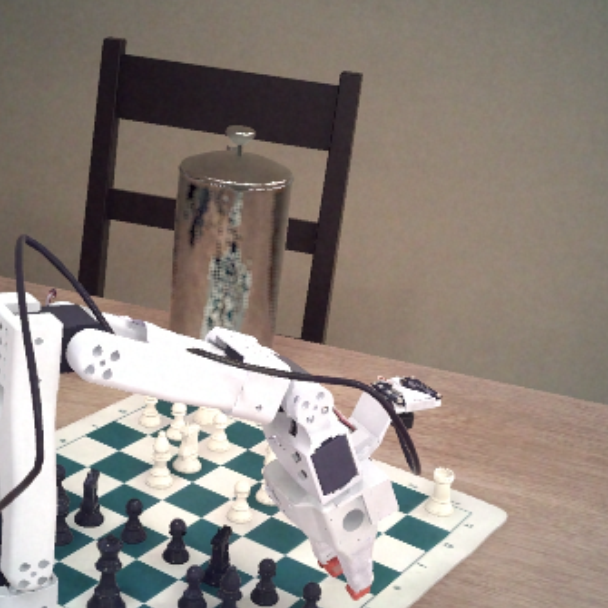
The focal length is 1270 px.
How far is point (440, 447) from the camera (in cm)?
111.7
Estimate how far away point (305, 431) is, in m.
0.707
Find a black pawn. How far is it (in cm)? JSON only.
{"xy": [195, 572], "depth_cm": 84.1}
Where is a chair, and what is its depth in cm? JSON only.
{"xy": [327, 113], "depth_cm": 193.9}
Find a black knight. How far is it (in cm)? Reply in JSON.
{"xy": [86, 516], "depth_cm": 93.5}
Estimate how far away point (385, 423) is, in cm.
75.8
